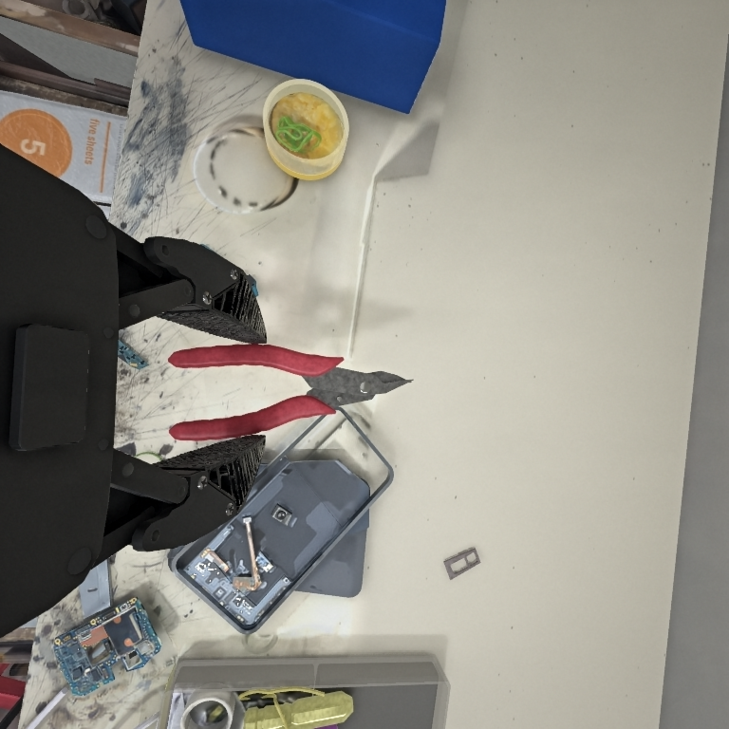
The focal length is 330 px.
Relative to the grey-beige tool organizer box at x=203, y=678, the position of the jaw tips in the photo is higher.
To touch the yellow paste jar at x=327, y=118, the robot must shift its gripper 0.025 m to the right, 0.215 m up and 0.054 m forward.
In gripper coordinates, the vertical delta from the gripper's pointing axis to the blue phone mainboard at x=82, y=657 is 0.196 m down.
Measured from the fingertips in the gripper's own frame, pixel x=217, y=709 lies 0.058 m to the left, 0.240 m down and 0.058 m forward.
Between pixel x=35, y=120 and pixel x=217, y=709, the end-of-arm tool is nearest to pixel x=217, y=709.
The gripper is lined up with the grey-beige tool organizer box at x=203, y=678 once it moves 0.066 m to the left and 0.214 m down.
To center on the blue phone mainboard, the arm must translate left.
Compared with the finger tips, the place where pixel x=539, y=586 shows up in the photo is lower.
